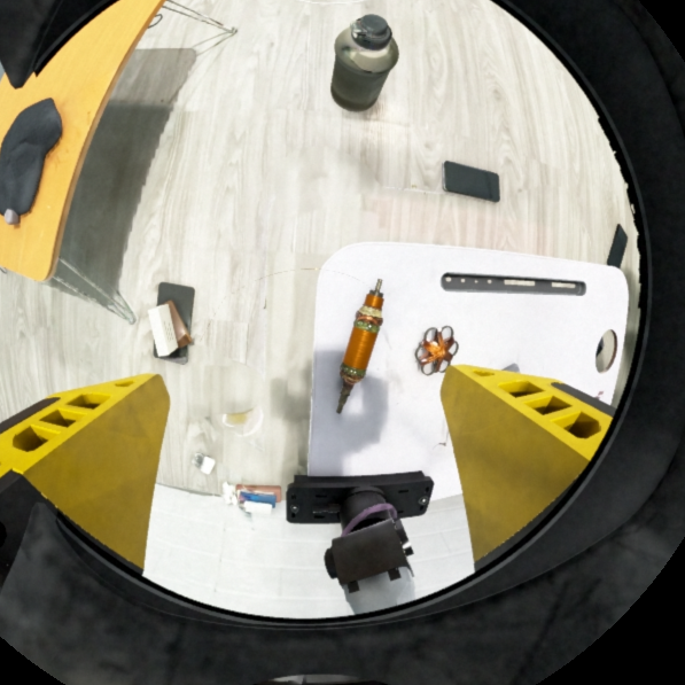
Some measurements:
Which way should you move, and how far in each direction, so you point directly at the point at [337, 421], in cm?

4.5 centimetres to the right and 23.5 centimetres down

Teleop here — fingers closer to the orange motor rotor near [365, 335] or the orange flower shaped trinket near [437, 344]?

The orange motor rotor

hey which is nearer the gripper tips, the point at [321, 376] or the point at [464, 290]?

The point at [321, 376]

What's the approach distance from the fingertips to the point at [337, 421], in cm?

17.7 centimetres

